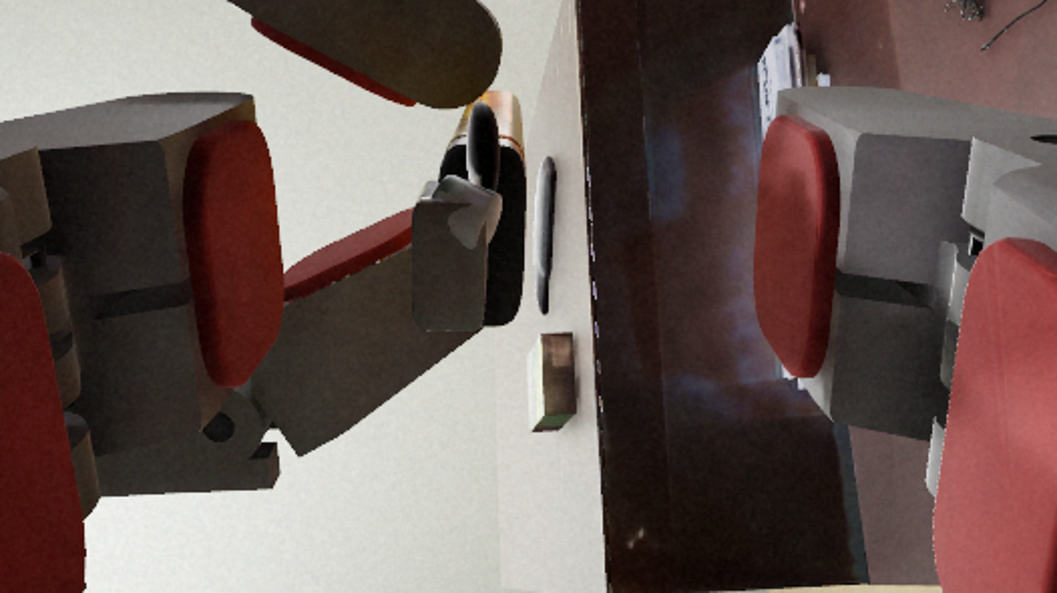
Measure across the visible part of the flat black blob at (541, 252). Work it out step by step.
Physical span: about 13.5 cm
Opposite edges: (539, 311), (547, 154)
Span in pixels = sqrt((547 - 539)^2 + (311 - 154)^2) = 157 px
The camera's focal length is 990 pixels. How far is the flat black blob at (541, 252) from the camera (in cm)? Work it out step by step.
Distance from the camera = focal length * physical span / span in pixels = 990 * 13.5 / 157 = 85.1 cm
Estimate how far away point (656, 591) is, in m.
0.608
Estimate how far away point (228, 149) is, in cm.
11.8
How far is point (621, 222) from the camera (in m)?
0.664
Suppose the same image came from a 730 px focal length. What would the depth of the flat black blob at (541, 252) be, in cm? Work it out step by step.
Distance from the camera = focal length * physical span / span in pixels = 730 * 13.5 / 157 = 62.8 cm
